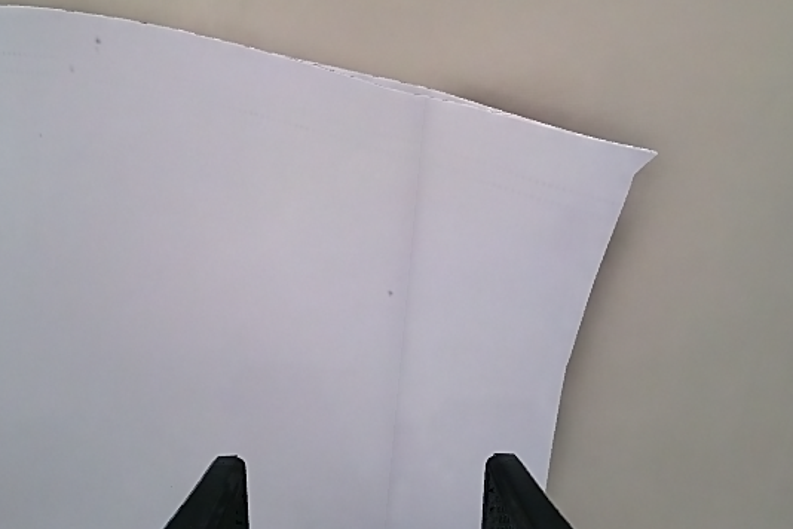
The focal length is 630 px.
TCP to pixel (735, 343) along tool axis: 10.0 cm
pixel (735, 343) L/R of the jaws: Right
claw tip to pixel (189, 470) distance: 20.3 cm
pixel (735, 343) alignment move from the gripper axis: 13.8 cm right, 2.4 cm down
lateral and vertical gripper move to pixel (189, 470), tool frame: 8.3 cm left, 11.7 cm down
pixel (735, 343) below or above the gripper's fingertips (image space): Above
